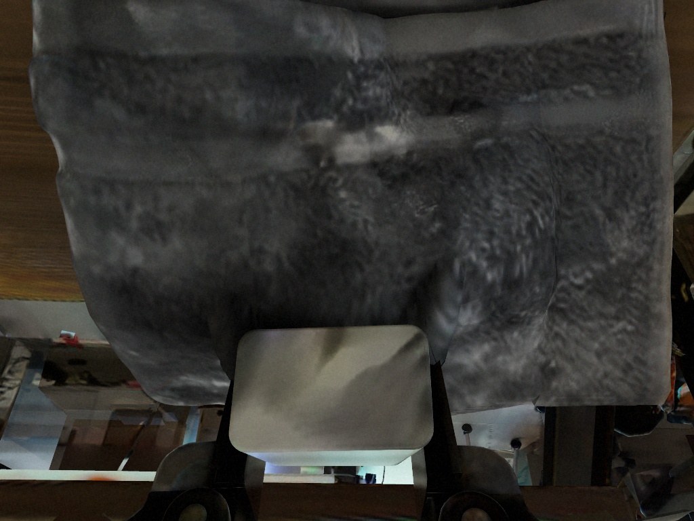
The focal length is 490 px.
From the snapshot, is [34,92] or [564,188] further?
[564,188]

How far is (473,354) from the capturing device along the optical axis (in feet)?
0.47

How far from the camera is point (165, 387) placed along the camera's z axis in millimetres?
148

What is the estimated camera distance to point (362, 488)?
0.689 ft

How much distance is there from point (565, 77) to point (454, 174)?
0.138 ft

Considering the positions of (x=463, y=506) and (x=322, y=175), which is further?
(x=322, y=175)

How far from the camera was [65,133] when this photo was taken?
10.8 cm

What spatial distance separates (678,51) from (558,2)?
0.231 feet

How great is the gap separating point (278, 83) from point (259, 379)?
6.6 centimetres

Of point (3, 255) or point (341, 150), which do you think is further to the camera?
point (3, 255)

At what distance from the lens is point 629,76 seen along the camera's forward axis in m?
0.13

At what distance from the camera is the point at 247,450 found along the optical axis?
0.09 metres

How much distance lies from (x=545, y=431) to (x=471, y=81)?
0.26m

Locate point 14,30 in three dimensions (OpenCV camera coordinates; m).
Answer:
(-0.112, -0.077, 0.163)

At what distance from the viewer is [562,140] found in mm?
135

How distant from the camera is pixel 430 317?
0.12m

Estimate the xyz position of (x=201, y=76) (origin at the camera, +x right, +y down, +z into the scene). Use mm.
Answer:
(-31, -40, 105)

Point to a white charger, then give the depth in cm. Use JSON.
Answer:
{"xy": [333, 418], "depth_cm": 8.9}
